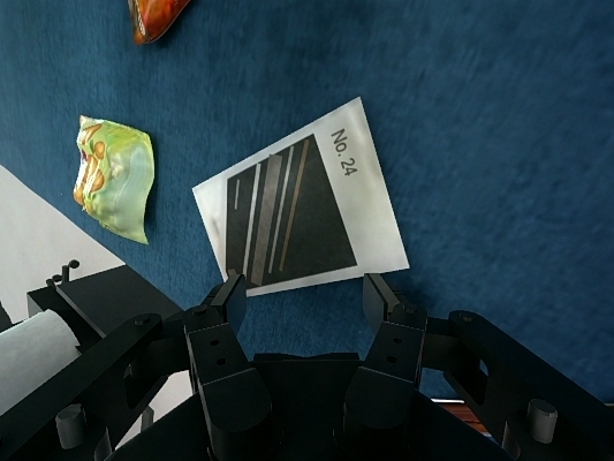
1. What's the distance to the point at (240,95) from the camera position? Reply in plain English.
Around 18.3 cm.
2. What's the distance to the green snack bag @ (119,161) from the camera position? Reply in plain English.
Around 22.9 cm.
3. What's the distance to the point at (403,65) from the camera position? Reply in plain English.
Around 13.6 cm.
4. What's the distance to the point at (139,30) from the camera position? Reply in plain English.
Around 20.2 cm.
